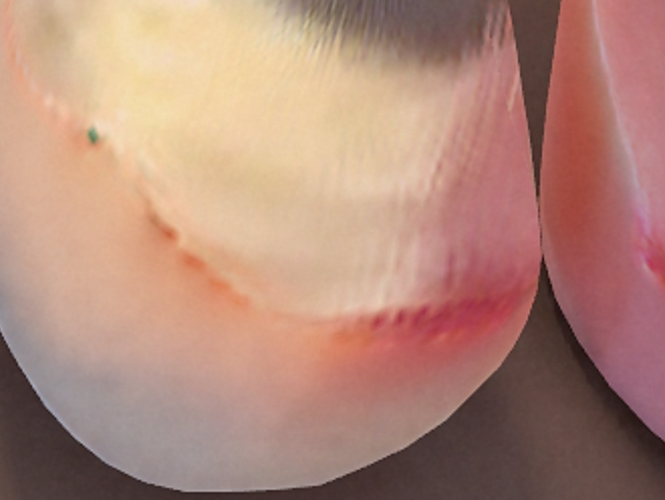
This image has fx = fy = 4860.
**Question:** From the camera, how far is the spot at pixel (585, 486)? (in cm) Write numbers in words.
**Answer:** sixty-four centimetres

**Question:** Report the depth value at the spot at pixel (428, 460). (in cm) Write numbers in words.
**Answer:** sixty-three centimetres

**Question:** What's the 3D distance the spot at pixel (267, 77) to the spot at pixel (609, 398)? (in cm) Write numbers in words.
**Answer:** ten centimetres

